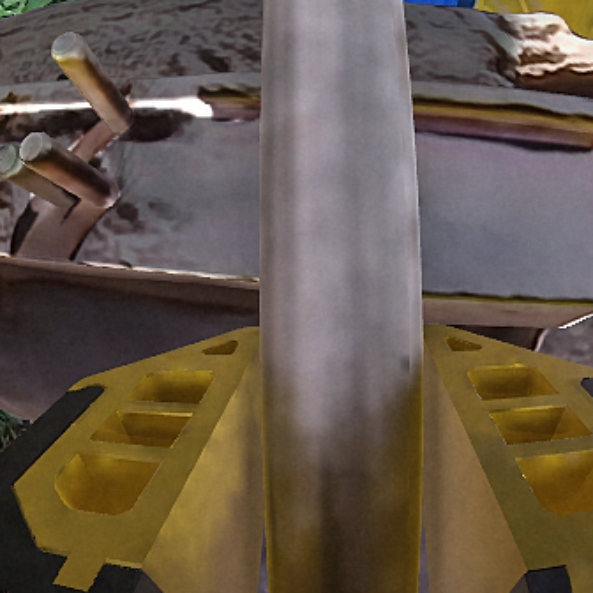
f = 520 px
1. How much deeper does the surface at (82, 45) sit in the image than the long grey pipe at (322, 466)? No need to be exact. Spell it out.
three centimetres
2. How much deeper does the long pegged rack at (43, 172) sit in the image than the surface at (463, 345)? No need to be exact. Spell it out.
two centimetres
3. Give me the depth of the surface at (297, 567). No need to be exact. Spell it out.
seven centimetres
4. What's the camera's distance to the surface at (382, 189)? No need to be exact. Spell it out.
seven centimetres
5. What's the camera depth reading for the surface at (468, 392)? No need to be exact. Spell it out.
seven centimetres
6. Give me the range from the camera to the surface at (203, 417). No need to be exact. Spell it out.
six centimetres
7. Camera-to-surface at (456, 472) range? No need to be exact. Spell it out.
six centimetres
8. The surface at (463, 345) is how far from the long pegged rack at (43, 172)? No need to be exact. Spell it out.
ten centimetres
